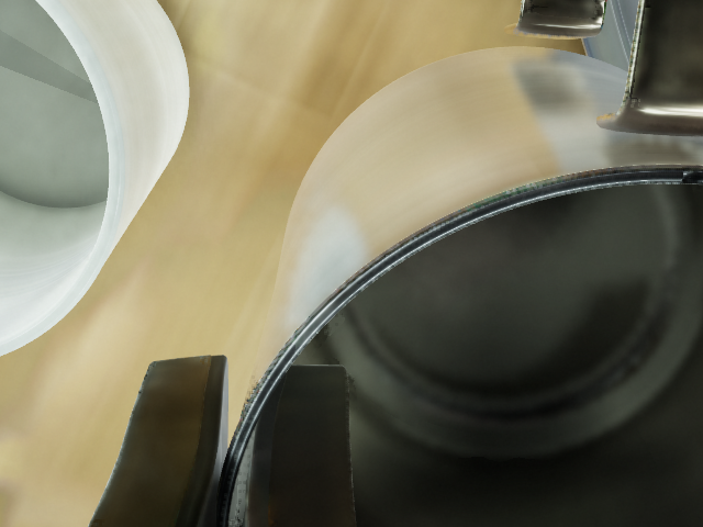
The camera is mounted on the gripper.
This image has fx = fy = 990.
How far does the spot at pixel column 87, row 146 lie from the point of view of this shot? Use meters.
About 0.232 m.

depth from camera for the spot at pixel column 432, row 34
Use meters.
About 0.226 m.

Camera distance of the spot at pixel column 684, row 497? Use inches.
About 5.2 in.

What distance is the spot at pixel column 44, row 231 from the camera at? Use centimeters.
About 22.1 cm.

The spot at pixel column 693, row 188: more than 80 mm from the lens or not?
Yes.

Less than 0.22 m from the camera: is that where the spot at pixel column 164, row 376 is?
Yes.

